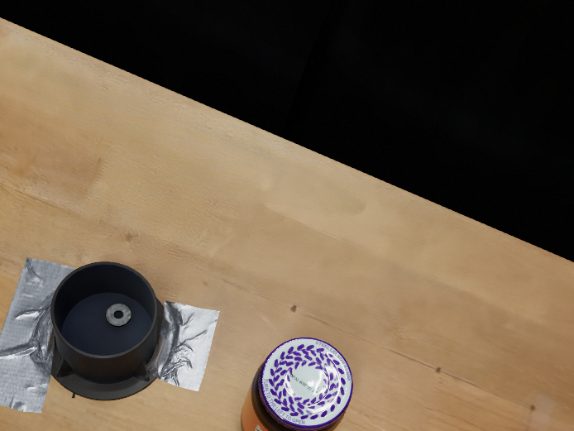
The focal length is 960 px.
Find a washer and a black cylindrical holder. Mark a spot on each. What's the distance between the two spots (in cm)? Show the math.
Washer: at (117, 322), depth ≈ 78.4 cm
Black cylindrical holder: at (79, 311), depth ≈ 78.6 cm
Gap in the image plane ≈ 3.2 cm
Depth gap = 78.6 - 78.4 = 0.2 cm
Total distance = √(gap in the image plane² + depth gap²) = √(3.2² + 0.2²) = 3.2 cm
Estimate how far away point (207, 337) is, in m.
0.80
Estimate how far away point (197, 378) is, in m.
0.79
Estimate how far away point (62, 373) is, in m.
0.76
